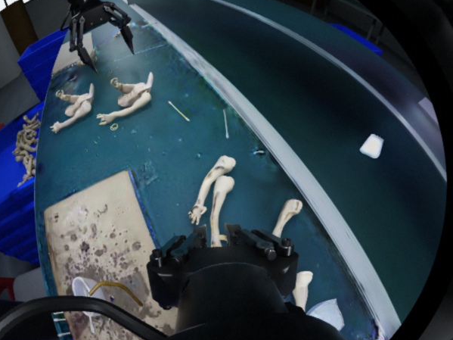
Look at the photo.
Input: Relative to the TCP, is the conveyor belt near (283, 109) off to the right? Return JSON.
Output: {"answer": true}
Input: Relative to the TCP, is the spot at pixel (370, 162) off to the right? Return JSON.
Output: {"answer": true}
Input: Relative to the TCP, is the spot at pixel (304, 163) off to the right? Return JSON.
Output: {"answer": true}
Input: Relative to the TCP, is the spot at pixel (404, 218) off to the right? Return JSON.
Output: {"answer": true}
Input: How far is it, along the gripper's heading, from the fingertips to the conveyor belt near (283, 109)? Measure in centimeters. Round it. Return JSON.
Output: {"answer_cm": 15}
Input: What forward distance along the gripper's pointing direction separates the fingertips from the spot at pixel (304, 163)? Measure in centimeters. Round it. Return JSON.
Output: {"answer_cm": 8}
